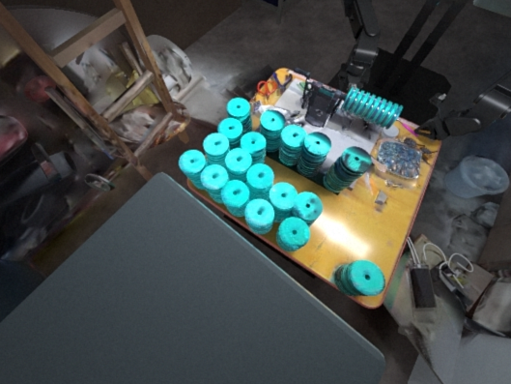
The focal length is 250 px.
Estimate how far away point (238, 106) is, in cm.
81.5
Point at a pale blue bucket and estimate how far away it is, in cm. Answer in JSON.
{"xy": [481, 175], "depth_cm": 138.2}
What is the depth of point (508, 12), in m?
0.338
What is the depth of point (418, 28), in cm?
119.1
